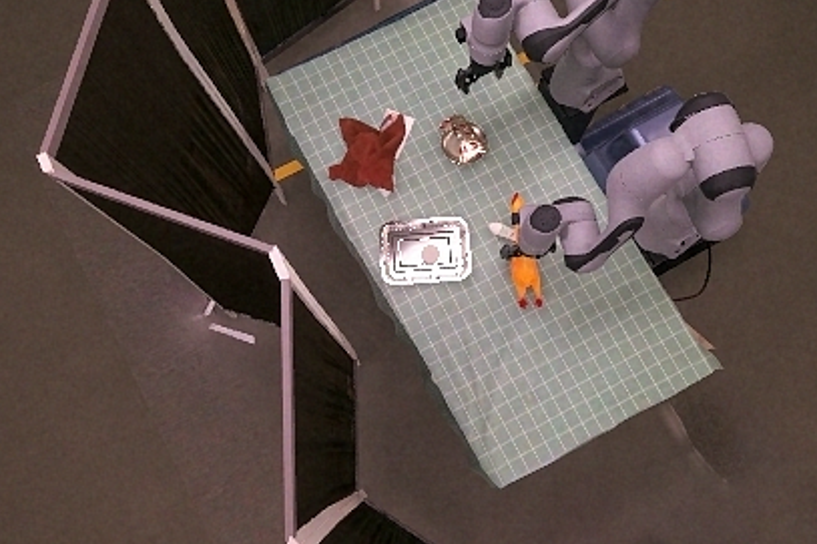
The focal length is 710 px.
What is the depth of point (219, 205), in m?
2.211
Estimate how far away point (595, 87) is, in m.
2.021
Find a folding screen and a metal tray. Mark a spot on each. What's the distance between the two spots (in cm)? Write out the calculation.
Folding screen: at (139, 127), depth ≈ 160.5 cm
Metal tray: at (442, 229), depth ≈ 204.0 cm
Difference in the image plane ≈ 73.7 cm
Depth difference = 204.0 − 160.5 = 43.5 cm
Total distance = √(difference in the image plane² + depth difference²) = √(73.7² + 43.5²) = 85.6 cm
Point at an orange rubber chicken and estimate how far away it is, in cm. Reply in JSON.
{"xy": [520, 269], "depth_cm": 195.0}
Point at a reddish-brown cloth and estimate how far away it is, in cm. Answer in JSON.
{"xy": [376, 161], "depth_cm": 203.4}
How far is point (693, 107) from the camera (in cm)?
136.9
